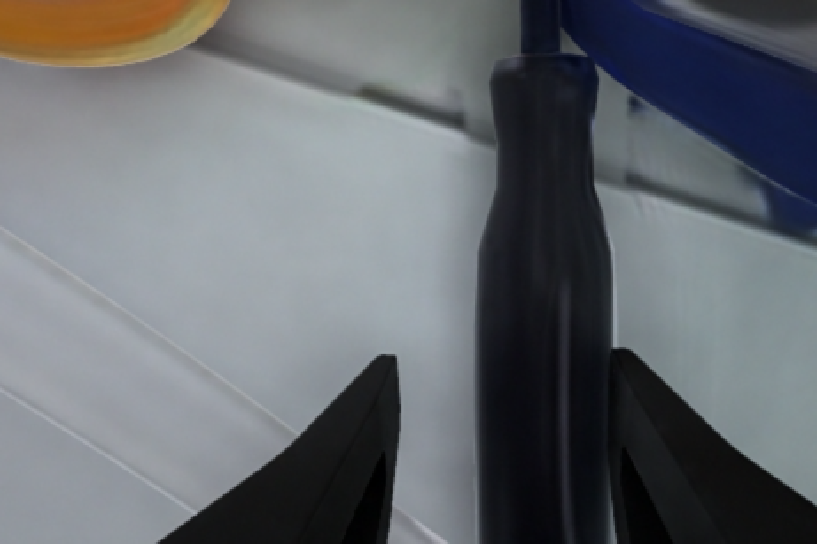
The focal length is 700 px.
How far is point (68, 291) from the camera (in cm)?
10.1
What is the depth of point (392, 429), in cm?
10.9
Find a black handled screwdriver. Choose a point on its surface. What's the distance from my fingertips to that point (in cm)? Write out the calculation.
Where the fingertips would meet: pixel (501, 383), depth ≈ 11.4 cm
Black handled screwdriver: pixel (544, 465), depth ≈ 10.7 cm
Forward = object depth - fingertip depth = 10.7 - 11.4 = -0.7 cm
Right of the fingertips ≈ 0.6 cm
Down from the fingertips ≈ 1.1 cm
Distance = √(forward² + right² + down²) = √((-0.7)² + 0.6² + 1.1²) = 1.4 cm
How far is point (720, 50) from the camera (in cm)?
11.9
